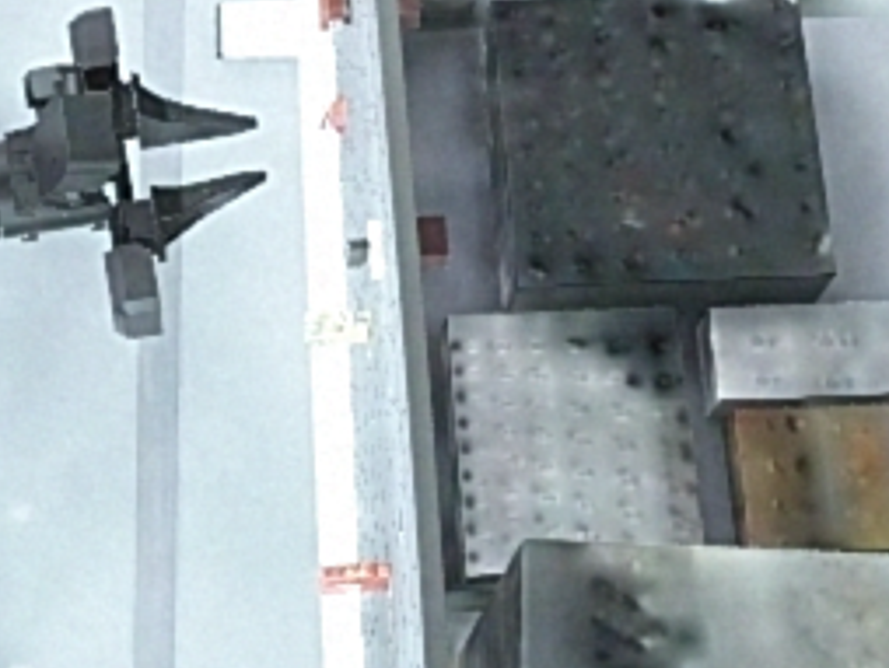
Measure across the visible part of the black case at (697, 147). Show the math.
Actual span ~ 24.1 cm
Edge pixels: (490, 166), (818, 137)
Apparent span = sqrt((818 - 490)**2 + (166 - 137)**2) = 329 px
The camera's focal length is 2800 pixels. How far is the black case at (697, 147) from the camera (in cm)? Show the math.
Depth = focal length * actual span / apparent span = 2800 * 24.1 / 329 = 205.1 cm
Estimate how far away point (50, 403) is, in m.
2.896
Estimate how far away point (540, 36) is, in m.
2.080
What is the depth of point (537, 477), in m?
1.985
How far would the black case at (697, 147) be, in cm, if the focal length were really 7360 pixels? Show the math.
Depth = focal length * actual span / apparent span = 7360 * 24.1 / 329 = 539.1 cm
